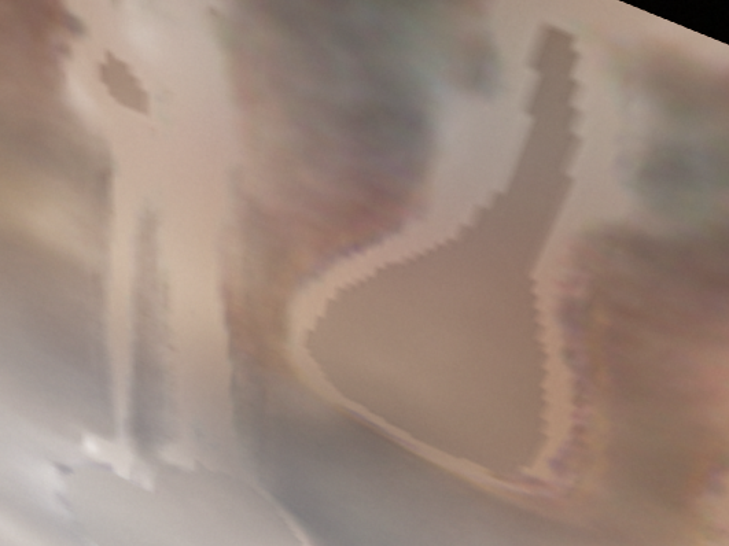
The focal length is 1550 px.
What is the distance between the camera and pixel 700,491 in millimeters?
355
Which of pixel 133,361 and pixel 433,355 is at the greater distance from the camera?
pixel 133,361
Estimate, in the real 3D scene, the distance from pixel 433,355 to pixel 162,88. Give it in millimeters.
93
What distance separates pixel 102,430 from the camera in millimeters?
488
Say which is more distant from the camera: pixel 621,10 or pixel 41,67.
pixel 41,67
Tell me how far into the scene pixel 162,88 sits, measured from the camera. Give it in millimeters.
304
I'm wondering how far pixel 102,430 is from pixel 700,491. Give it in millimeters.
208
